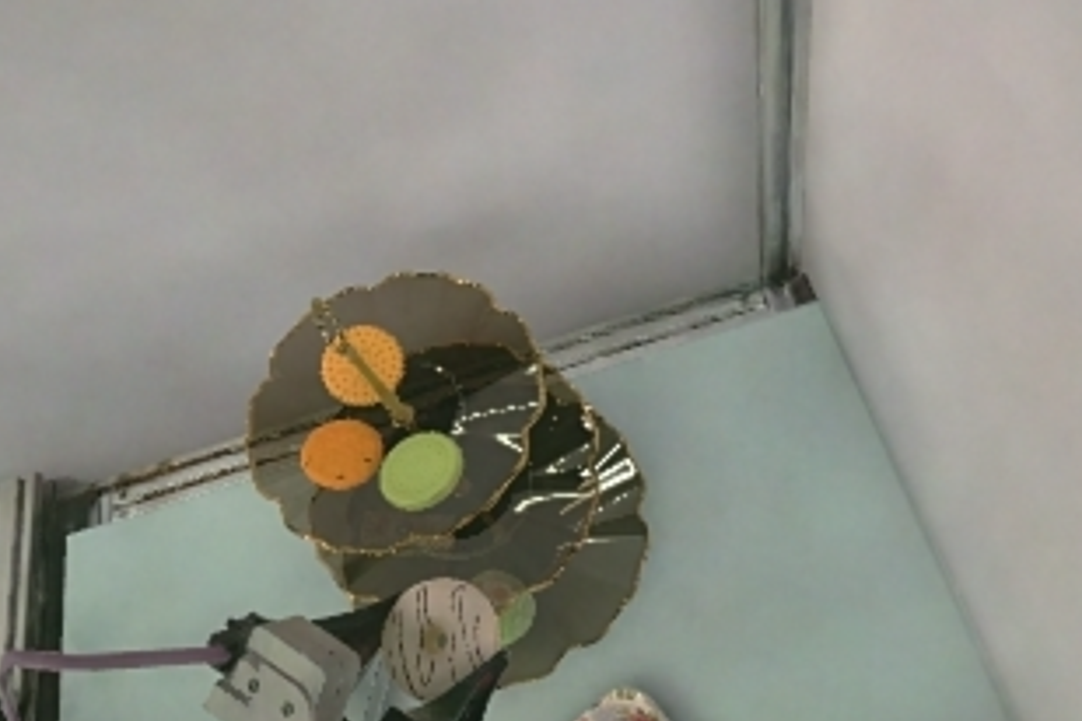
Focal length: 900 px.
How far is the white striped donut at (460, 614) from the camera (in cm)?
50.2
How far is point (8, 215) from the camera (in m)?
0.58
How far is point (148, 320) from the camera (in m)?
0.71
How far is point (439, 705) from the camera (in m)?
0.44
